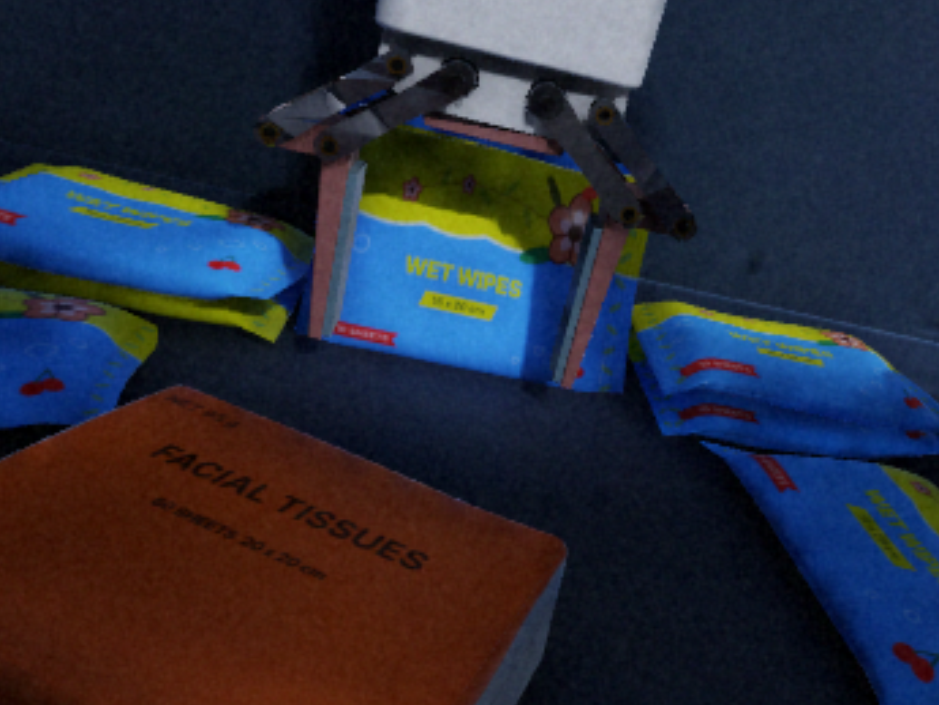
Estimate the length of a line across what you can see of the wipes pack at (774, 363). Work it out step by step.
Actual size ≈ 12.8 cm
Opposite edges: (640, 342), (919, 387)
Size in pixels = sqrt((919 - 640)^2 + (387 - 342)^2) = 283 px
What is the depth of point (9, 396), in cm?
22.6
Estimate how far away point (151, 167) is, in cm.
37.7
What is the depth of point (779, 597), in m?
0.251
